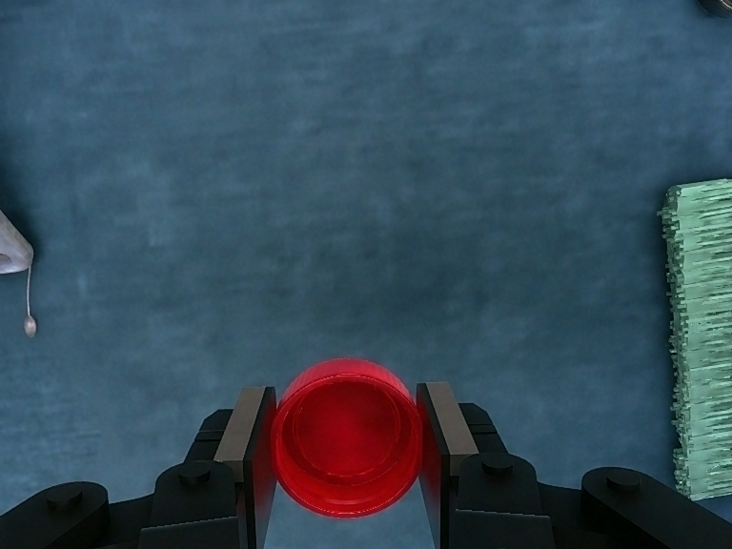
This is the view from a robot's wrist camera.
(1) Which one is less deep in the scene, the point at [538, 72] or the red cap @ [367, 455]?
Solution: The red cap @ [367, 455] sits closer.
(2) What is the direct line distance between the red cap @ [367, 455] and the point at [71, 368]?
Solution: Around 134 mm, point to point.
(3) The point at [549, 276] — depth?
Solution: Roughly 243 mm.
